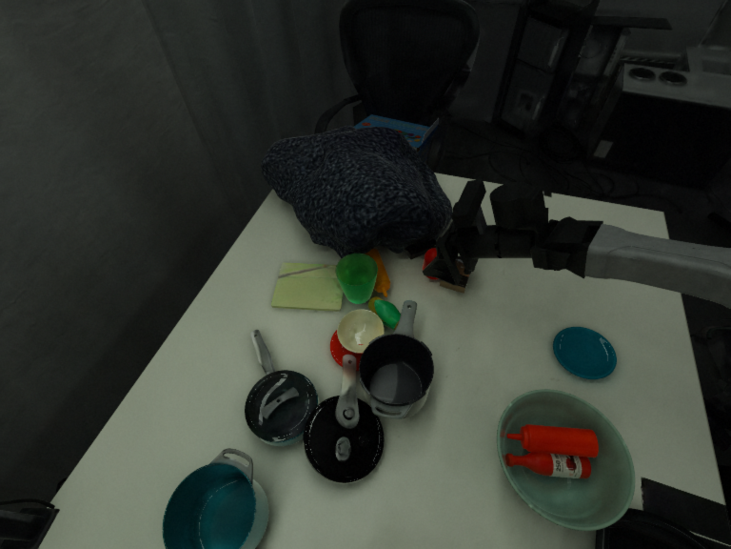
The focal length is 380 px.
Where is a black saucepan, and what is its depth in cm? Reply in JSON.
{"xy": [404, 358], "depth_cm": 65.9}
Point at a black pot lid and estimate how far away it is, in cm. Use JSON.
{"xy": [351, 437], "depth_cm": 56.0}
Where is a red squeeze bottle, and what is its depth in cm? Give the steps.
Position in the image: (542, 438)
Endpoints: (551, 453), (553, 426)
Size in pixels = √((553 − 551)² + (453 − 426)²) = 27 px
Physical size ≈ 3.6 cm
Distance from the camera = focal length × physical size / size in pixels = 380 × 3.6 / 27 = 50.7 cm
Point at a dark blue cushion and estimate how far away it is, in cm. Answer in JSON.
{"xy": [410, 206], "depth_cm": 67.1}
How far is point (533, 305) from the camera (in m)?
0.73
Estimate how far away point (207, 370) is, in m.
0.67
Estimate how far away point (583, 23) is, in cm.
190.5
